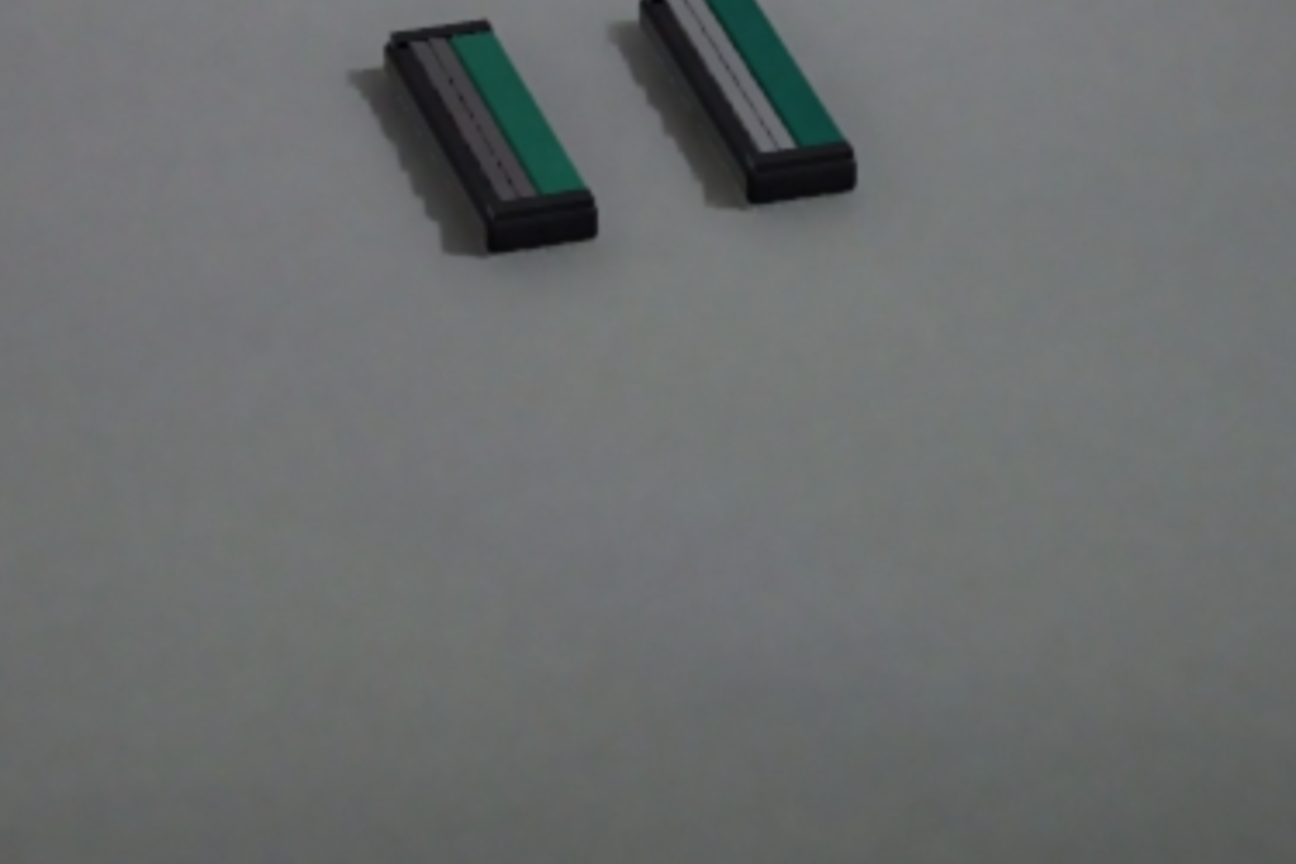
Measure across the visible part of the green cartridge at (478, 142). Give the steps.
Physical size: about 1.1 cm
Opposite edges: (438, 166), (538, 109)
Apparent size = sqrt((538 - 438)^2 + (166 - 109)^2) = 115 px
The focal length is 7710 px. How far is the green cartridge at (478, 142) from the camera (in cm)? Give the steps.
Depth = focal length * physical size / apparent size = 7710 * 1.1 / 115 = 73.7 cm
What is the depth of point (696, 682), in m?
0.661
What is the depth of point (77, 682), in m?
0.660
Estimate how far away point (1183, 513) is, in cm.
68.4
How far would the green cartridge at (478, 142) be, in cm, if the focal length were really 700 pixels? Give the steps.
Depth = focal length * physical size / apparent size = 700 * 1.1 / 115 = 6.7 cm
